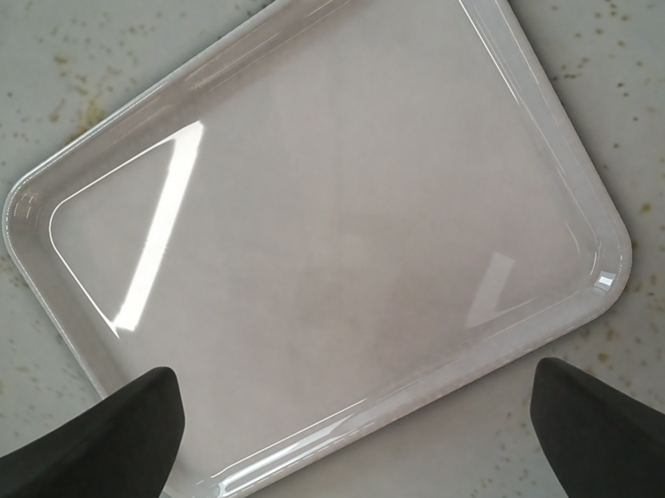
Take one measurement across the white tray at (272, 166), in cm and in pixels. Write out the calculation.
Physical span: about 26.3 cm
Edges: (70, 350), (557, 96)
Apparent span = sqrt((557 - 70)^2 + (350 - 96)^2) = 549 px
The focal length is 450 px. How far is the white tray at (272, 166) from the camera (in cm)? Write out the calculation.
Distance = focal length * physical span / apparent span = 450 * 26.3 / 549 = 21.6 cm
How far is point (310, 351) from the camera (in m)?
0.227
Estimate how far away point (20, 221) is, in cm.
22.5
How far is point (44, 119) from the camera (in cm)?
22.6
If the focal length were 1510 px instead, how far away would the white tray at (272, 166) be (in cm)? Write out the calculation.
Distance = focal length * physical span / apparent span = 1510 * 26.3 / 549 = 72.3 cm
